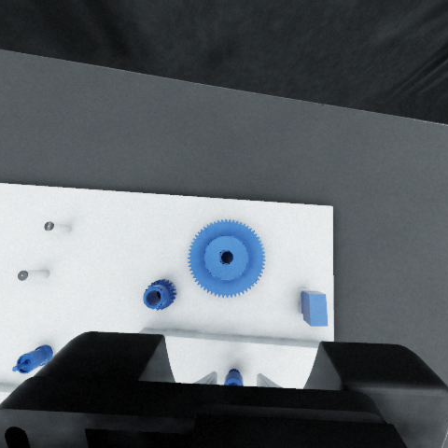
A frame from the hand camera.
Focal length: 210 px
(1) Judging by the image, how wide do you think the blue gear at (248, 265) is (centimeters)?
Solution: 6.1 cm
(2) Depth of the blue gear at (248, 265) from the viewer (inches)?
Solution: 6.5 in
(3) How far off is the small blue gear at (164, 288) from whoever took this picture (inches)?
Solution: 6.3 in
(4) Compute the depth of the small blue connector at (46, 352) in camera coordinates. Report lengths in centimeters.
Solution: 16.0 cm
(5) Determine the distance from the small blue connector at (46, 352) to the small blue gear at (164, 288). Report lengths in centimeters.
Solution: 10.5 cm
